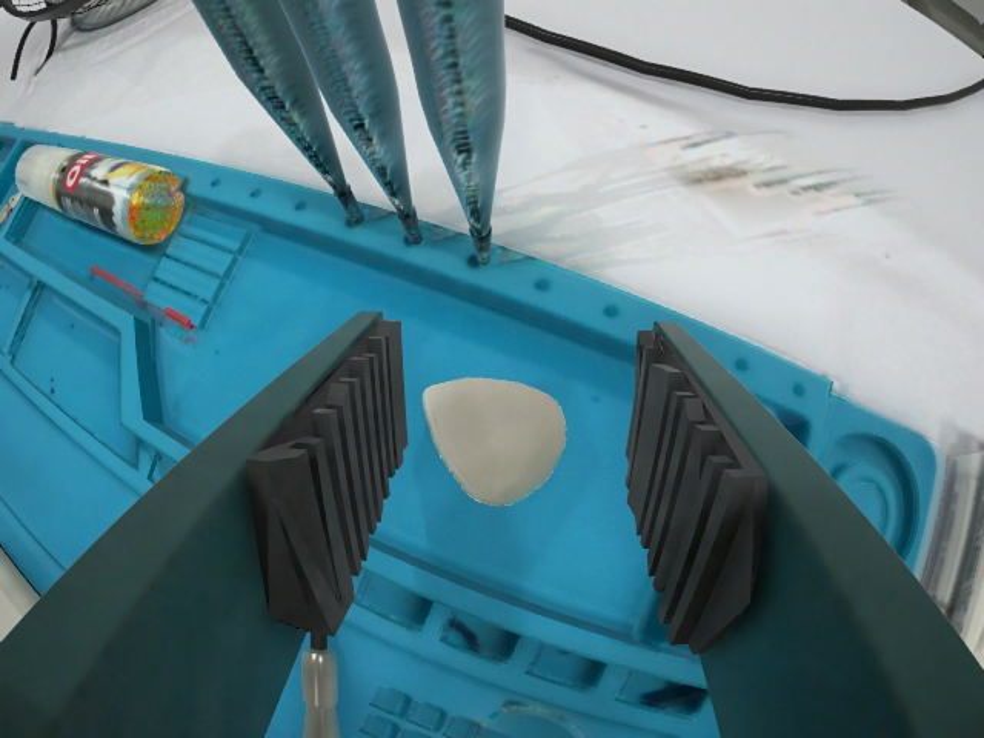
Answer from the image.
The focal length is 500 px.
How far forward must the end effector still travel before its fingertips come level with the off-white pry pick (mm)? 10
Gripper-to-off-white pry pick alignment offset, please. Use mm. left 3; down 20
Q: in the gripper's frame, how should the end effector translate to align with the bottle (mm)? left 150; up 51
